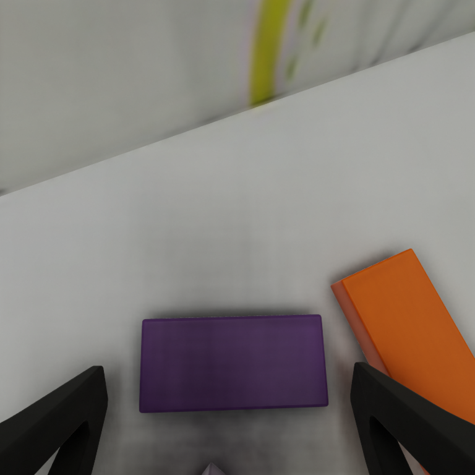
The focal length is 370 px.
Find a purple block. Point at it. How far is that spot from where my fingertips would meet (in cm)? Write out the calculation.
Where the fingertips would meet: at (230, 380), depth: about 11.2 cm
Purple block: at (235, 380), depth: about 11.6 cm
Forward = object depth - fingertip depth = 11.6 - 11.2 = 0.4 cm
Right of the fingertips: about 0.2 cm
Down from the fingertips: about 0.2 cm
Distance = sqrt(forward^2 + right^2 + down^2) = sqrt(0.4^2 + 0.2^2 + 0.2^2) = 0.5 cm
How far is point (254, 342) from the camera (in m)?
0.119
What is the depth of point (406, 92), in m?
0.162
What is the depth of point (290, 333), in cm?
12.0
